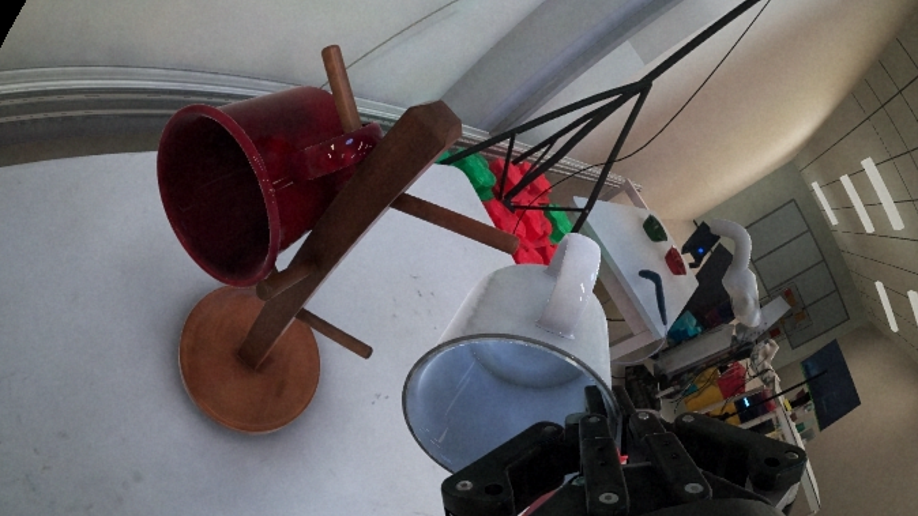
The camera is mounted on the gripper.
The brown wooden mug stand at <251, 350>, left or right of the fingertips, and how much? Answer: 0.278 m to the left
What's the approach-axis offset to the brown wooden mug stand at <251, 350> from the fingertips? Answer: about 0.066 m
